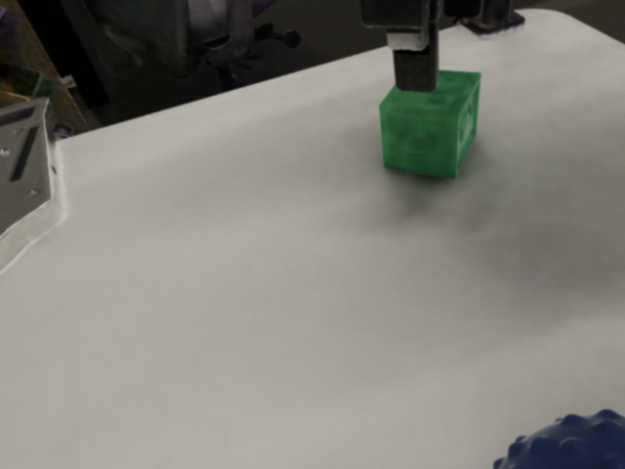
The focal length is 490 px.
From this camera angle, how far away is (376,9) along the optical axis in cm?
20.5

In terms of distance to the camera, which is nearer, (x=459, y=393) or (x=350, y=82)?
(x=459, y=393)

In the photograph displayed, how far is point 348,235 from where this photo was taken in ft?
1.068

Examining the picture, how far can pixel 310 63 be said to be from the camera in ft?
6.330

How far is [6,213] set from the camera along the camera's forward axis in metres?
0.381

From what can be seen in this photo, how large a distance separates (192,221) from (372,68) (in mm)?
247

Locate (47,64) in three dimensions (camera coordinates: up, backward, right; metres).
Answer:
(0.536, -1.528, -0.839)

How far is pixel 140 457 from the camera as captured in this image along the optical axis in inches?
9.45

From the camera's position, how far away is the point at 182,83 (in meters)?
2.011

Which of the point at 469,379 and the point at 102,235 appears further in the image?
the point at 102,235

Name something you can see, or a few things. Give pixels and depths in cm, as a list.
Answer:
- green block [419, 119]: 32.8 cm

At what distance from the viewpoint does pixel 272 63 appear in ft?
6.536

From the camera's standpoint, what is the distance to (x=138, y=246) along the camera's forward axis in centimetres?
35.6

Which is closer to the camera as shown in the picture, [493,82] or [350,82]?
[493,82]

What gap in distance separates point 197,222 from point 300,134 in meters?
0.125

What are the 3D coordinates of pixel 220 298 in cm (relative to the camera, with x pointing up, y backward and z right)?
(-4.0, -30.6, -5.8)

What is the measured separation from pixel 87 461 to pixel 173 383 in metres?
0.054

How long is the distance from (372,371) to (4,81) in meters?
1.554
